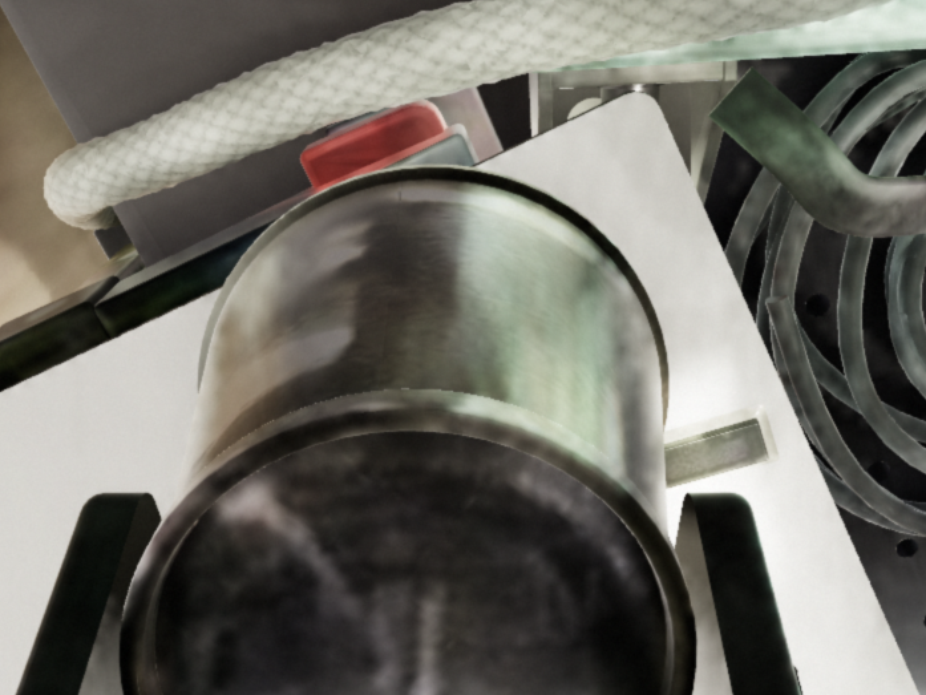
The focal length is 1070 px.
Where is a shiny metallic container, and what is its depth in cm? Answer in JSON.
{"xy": [437, 396], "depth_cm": 9.6}
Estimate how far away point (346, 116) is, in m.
0.215
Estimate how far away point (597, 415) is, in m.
0.110
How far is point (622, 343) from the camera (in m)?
0.133
